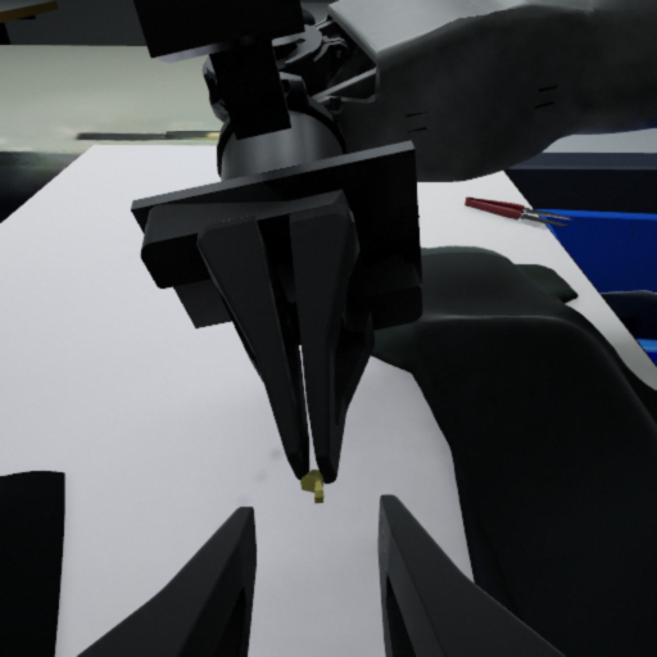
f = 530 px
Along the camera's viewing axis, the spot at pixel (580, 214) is 78.1 cm out.
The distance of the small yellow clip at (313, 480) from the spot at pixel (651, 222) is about 81.5 cm.
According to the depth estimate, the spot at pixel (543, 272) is 46.4 cm from the camera.
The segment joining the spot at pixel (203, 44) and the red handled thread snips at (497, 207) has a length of 47.3 cm.
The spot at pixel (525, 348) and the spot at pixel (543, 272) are 17.8 cm apart.
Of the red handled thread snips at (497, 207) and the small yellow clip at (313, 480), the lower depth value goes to the small yellow clip.
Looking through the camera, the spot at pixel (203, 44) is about 14.1 cm away.
